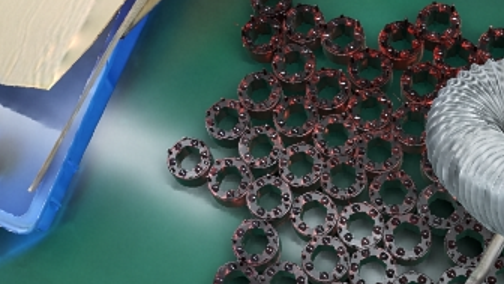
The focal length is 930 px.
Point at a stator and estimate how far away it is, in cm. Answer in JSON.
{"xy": [377, 98], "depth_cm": 100.5}
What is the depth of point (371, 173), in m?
0.977
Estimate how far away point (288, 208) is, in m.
0.969
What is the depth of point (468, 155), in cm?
77.6
